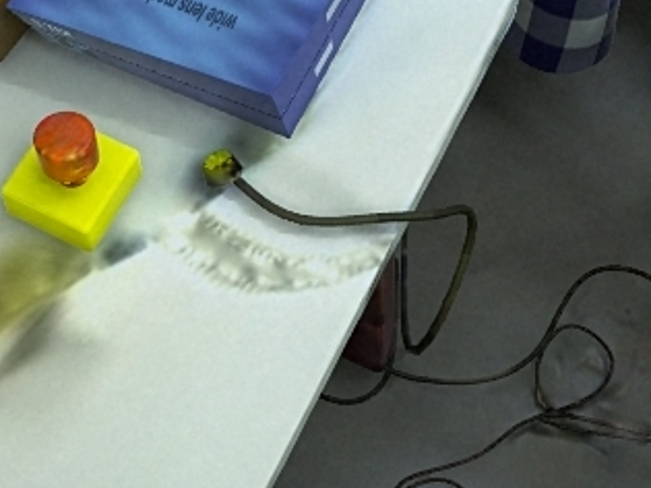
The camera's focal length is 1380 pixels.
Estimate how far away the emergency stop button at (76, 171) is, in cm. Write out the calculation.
Real span ≈ 7.6 cm
Endpoints: (43, 231), (99, 132)
Apparent span = sqrt((99 - 43)^2 + (231 - 132)^2) = 114 px
Distance = focal length * real span / apparent span = 1380 * 7.6 / 114 = 92.0 cm
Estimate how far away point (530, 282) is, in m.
1.727
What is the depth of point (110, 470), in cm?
84.2
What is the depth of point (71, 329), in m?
0.889
